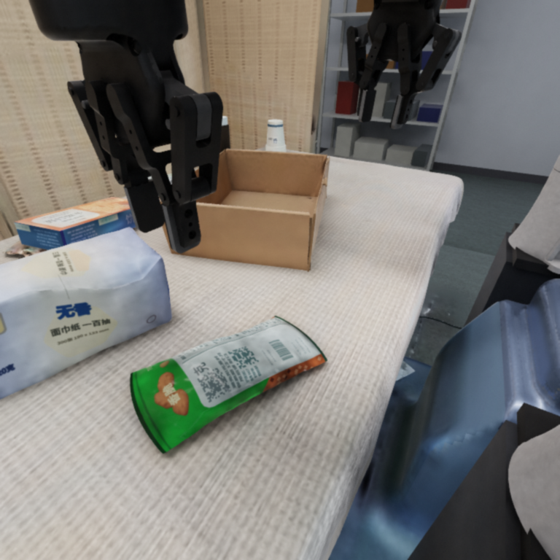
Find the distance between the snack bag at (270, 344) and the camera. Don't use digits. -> Three hundred sixty-six millimetres
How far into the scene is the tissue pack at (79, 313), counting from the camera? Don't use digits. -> Three hundred fifty-five millimetres
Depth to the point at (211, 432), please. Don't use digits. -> Three hundred eleven millimetres
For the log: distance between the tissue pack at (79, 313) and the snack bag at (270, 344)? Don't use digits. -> Two hundred thirteen millimetres
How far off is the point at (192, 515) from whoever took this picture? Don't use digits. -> Two hundred fifty-five millimetres
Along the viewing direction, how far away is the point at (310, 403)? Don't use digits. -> Three hundred thirty-nine millimetres
